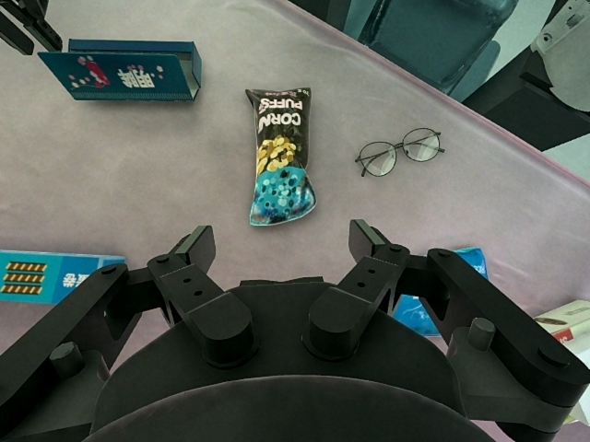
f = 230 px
Query: Work out whether the wire frame glasses seen at column 421, row 144 or pixel column 364, row 20 is the more distant one.
Result: Pixel column 364, row 20
Query: Tell me how far into the scene pixel column 488, row 356 sits, measured from the camera. Use millimetres.
Result: 62 millimeters
Query: depth from camera for pixel column 482, row 358
Use millimetres.
Result: 62 millimeters
Query: How far back from the lens is pixel column 301, row 163 in millimetres?
Result: 310 millimeters
Query: Which is closer to the camera if you compare pixel column 458, row 403 and the glasses case seen at column 125, row 63?
Result: Pixel column 458, row 403
Query: Compute the depth of pixel column 501, row 3 in camera coordinates. Use millimetres.
Result: 367 millimeters
